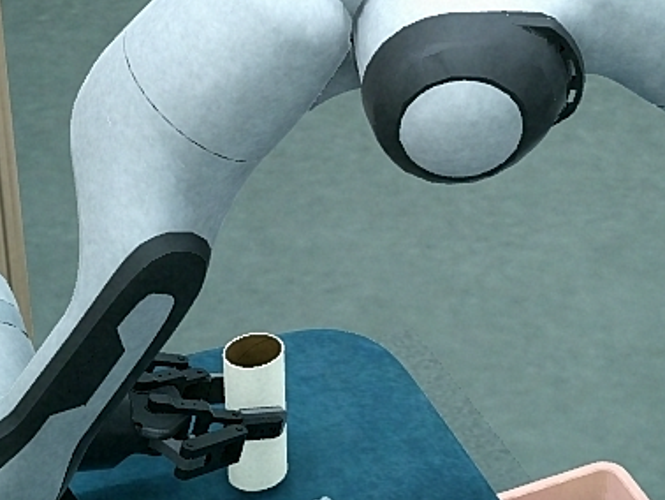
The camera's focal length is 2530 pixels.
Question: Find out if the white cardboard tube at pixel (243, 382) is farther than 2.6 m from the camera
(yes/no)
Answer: no

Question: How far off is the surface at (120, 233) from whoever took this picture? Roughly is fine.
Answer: approximately 1.4 m

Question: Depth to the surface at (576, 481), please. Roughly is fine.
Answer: approximately 2.3 m

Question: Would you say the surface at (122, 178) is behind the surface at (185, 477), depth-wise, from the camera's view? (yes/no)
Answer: no

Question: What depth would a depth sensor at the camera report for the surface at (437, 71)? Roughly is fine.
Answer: approximately 1.4 m

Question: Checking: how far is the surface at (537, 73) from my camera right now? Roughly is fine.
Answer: approximately 1.4 m

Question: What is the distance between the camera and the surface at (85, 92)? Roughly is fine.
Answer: approximately 1.5 m

